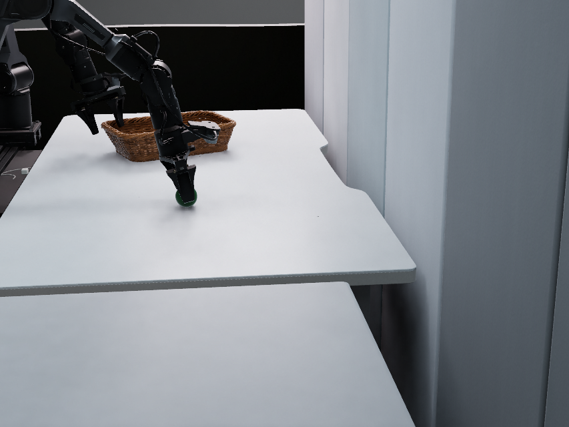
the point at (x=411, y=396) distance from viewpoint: 160cm
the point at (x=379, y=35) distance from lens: 175cm
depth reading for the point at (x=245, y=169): 206cm
